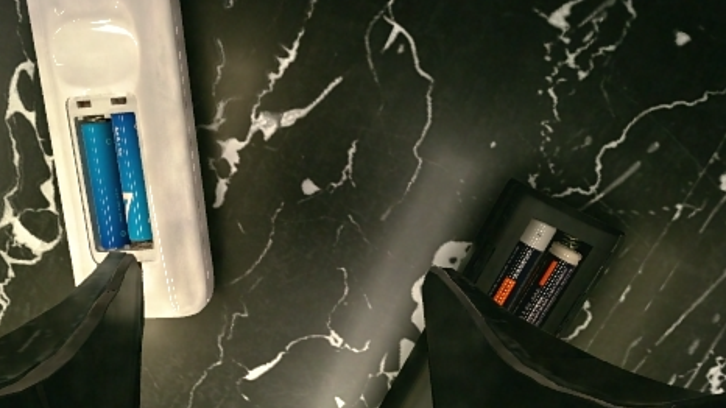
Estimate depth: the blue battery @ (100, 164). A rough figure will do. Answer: 19 cm
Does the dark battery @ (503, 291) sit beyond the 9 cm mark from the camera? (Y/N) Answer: Y
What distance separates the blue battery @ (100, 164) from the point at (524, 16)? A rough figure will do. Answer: 15 cm
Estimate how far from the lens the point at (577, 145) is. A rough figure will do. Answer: 20 cm
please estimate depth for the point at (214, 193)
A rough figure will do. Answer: 21 cm
